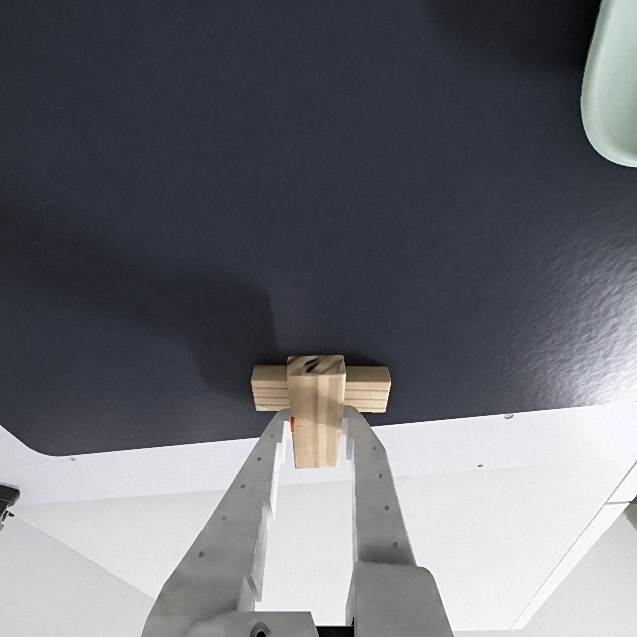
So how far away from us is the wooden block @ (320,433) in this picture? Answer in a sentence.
The z-distance from the camera to the wooden block @ (320,433) is 13.0 centimetres.
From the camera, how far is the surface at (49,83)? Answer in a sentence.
From the lens, the surface at (49,83) is about 8.5 centimetres away.
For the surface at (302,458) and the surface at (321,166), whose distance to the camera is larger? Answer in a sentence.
Of the surface at (302,458) and the surface at (321,166), the one with the larger depth is the surface at (302,458).
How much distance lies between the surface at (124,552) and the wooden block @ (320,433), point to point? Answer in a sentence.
The actual distance between the surface at (124,552) and the wooden block @ (320,433) is close to 33.1 centimetres.
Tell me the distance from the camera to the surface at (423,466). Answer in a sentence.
From the lens, the surface at (423,466) is about 19.9 centimetres away.
